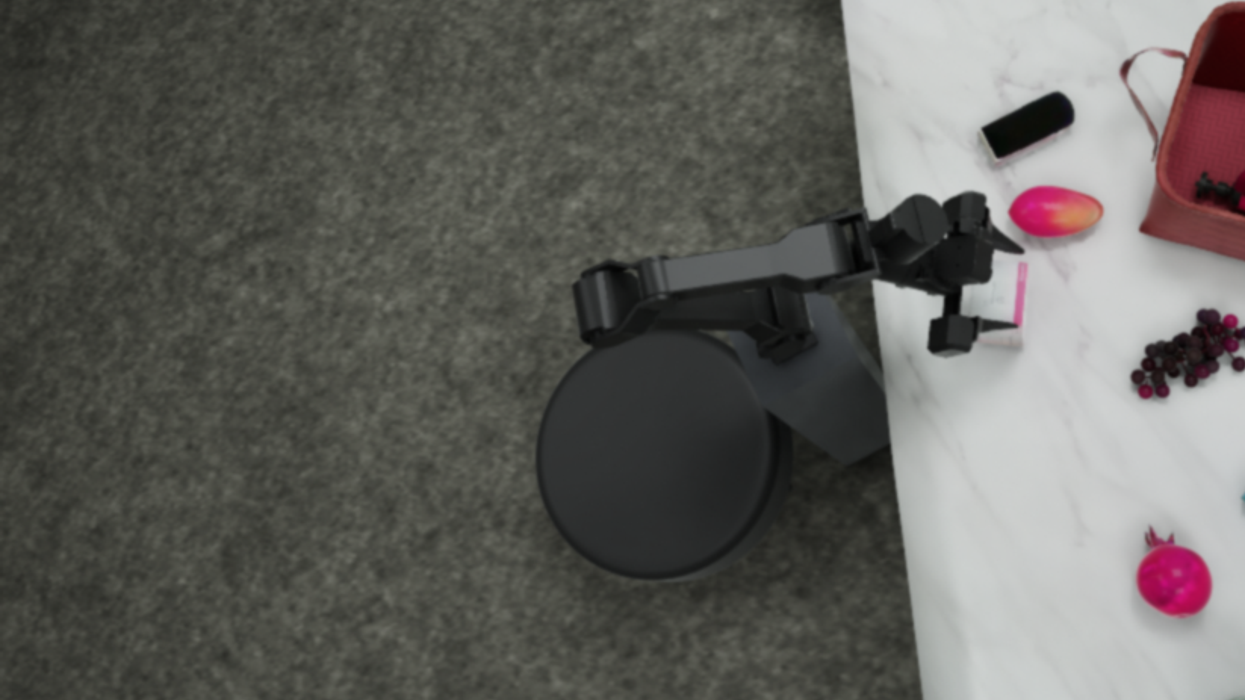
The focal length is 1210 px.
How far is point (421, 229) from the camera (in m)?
2.585
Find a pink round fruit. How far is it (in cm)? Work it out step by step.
Location: (1174, 593)
Edges: (1163, 613), (1183, 547)
Apparent size = sqrt((1183 - 1163)^2 + (613 - 547)^2) = 69 px
Real size: about 7.8 cm
Distance = focal length * real size / apparent size = 1210 * 7.8 / 69 = 136.8 cm
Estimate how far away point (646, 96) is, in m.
2.561
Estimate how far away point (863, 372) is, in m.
1.667
